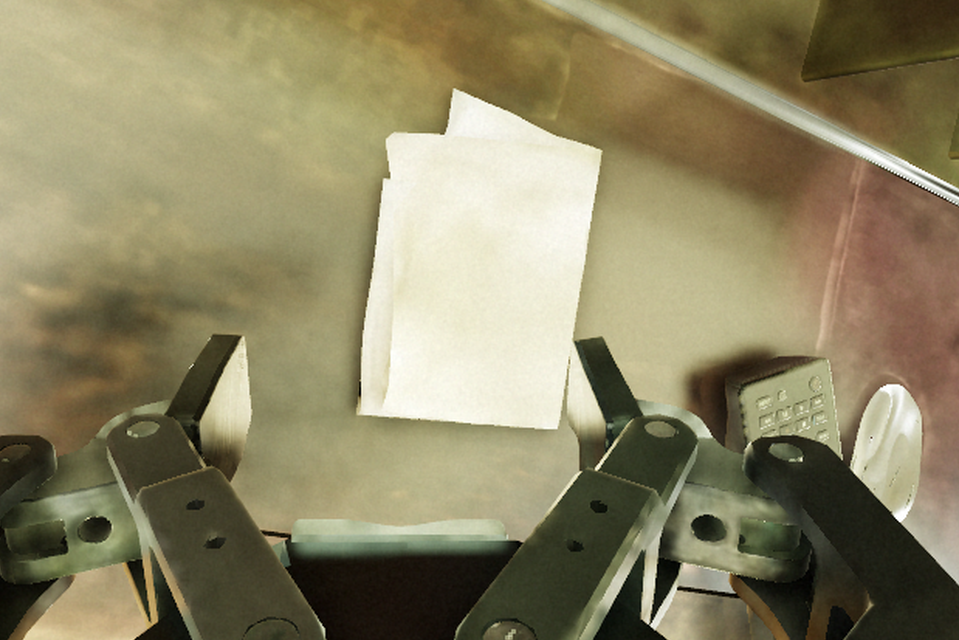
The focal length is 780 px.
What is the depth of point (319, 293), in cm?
28.1
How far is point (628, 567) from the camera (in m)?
0.099
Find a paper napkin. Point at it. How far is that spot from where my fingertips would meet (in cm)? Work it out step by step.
Where the fingertips would meet: at (410, 360), depth: about 18.4 cm
Paper napkin: at (513, 282), depth: about 29.8 cm
Ahead = object depth - fingertip depth = 29.8 - 18.4 = 11.4 cm
Right of the fingertips: about 3.7 cm
Down from the fingertips: about -1.3 cm
Total distance = sqrt(ahead^2 + right^2 + down^2) = sqrt(11.4^2 + 3.7^2 + (-1.3)^2) = 12.1 cm
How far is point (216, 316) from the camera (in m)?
0.267
